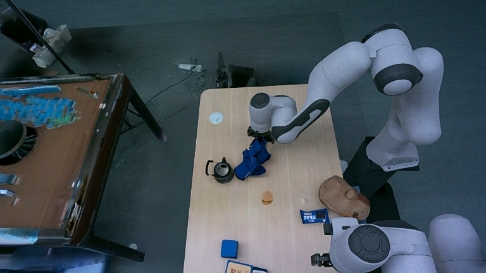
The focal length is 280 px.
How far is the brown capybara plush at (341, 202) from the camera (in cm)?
112.0
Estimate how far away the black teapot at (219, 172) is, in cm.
127.4
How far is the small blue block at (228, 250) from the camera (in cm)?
107.3
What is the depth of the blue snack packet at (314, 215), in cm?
119.3
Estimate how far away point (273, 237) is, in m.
1.145
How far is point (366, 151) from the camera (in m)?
1.287
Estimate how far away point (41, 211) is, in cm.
125.3
